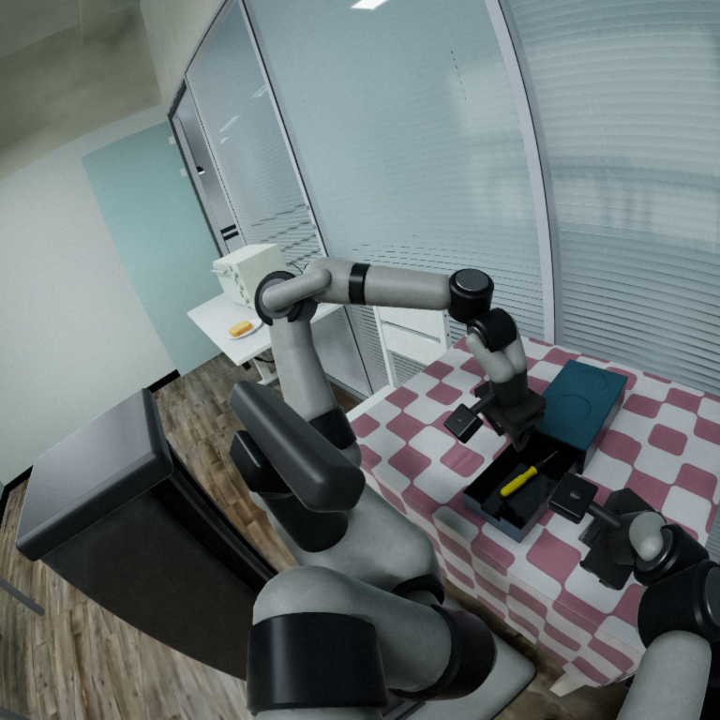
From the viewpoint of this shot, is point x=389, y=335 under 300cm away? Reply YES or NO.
YES
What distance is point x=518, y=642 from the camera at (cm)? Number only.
87.7
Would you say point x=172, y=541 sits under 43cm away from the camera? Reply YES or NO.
YES
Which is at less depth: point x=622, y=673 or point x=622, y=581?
point x=622, y=581
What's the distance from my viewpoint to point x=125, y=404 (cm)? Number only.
24.3
